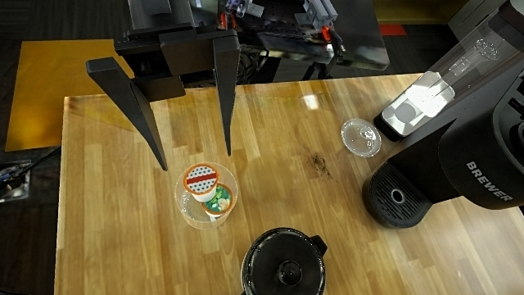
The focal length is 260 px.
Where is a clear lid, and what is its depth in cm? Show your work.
Pixel: (367, 141)
Edges: (345, 122), (376, 153)
Size in the image = sqrt((376 - 345)**2 + (153 - 122)**2) = 44 px
Physical size ~ 9.3 cm
Depth = focal length * physical size / size in the image = 260 * 9.3 / 44 = 55.0 cm
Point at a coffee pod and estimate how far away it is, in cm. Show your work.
Pixel: (197, 185)
Edges: (195, 199), (205, 163)
Size in the image = sqrt((205 - 195)**2 + (199 - 163)**2) = 37 px
Physical size ~ 5.4 cm
Depth = focal length * physical size / size in the image = 260 * 5.4 / 37 = 37.9 cm
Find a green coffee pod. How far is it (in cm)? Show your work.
Pixel: (221, 199)
Edges: (207, 213), (229, 189)
Size in the image = sqrt((229 - 207)**2 + (213 - 189)**2) = 33 px
Physical size ~ 5.1 cm
Depth = focal length * physical size / size in the image = 260 * 5.1 / 33 = 40.2 cm
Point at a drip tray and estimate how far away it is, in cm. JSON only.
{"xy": [404, 206], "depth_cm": 50.6}
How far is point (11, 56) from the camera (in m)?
1.291
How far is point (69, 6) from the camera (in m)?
1.486
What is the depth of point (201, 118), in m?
0.531
